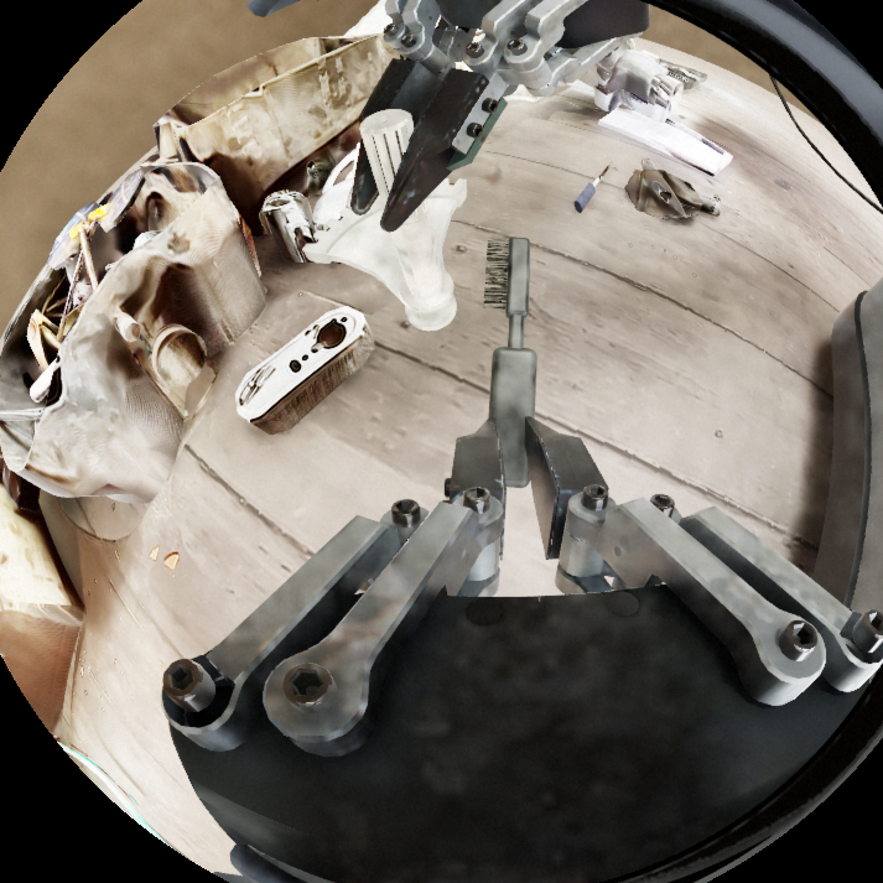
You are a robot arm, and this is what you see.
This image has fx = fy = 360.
Input: from the fingertips, is the crumpled dark brown sheet at (649, 182) under 80cm away
Reply YES or NO.
Output: YES.
